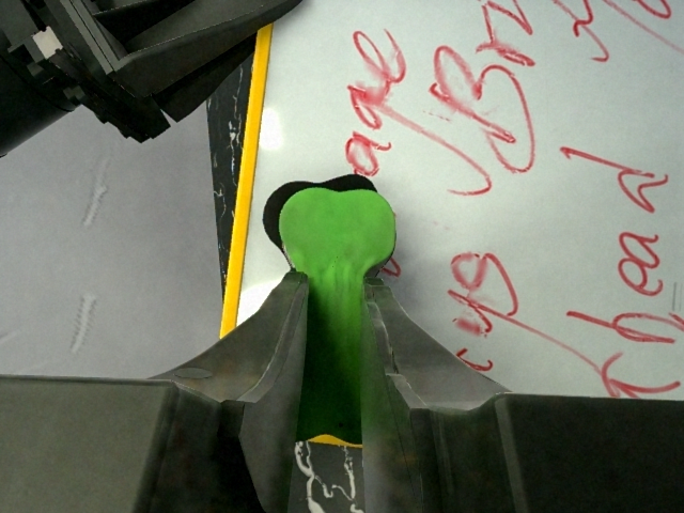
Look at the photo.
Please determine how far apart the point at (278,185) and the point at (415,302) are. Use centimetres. Around 7.1 cm, point to point.
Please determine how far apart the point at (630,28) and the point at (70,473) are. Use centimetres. Around 23.2 cm, point to point.
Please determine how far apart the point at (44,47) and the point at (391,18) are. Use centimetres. Around 12.6 cm, point to point.
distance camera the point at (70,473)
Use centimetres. The depth is 3.1 cm.
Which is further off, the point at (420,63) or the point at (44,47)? The point at (420,63), it's more distant.
